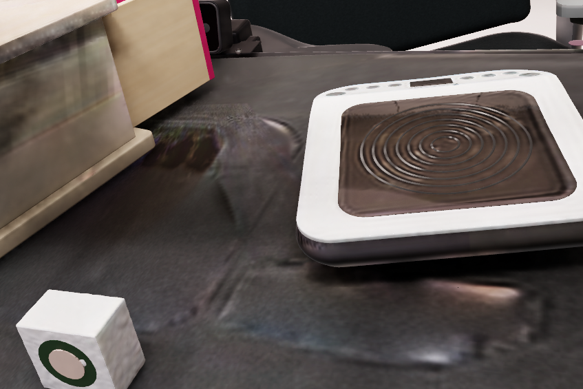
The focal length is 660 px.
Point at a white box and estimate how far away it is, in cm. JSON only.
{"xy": [81, 349], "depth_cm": 25.7}
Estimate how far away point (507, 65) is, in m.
0.510
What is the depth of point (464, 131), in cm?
36.3
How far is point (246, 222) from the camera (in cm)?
36.7
